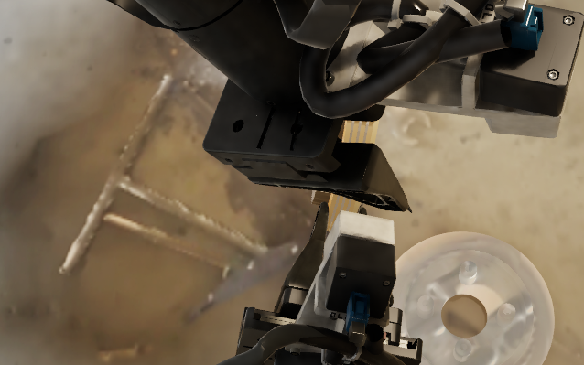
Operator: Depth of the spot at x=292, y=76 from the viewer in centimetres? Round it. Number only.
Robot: 36
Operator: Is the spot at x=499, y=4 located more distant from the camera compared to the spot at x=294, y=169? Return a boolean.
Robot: False
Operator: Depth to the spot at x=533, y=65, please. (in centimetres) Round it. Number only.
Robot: 32
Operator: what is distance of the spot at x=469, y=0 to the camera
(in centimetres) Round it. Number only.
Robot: 31
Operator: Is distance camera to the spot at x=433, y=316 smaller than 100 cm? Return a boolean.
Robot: True
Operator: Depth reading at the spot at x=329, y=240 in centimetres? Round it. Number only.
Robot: 49
